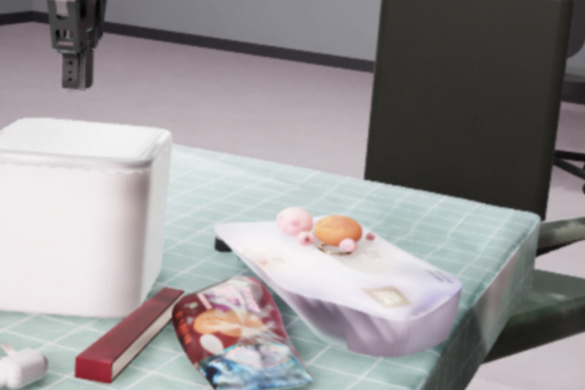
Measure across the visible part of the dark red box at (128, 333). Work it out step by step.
Actual size ~ 3.1 cm
Edge pixels: (120, 322), (142, 350)
Apparent size = sqrt((142 - 120)**2 + (350 - 322)**2) = 36 px
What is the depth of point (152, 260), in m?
0.936
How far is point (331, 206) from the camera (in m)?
1.272
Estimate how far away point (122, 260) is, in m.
0.869
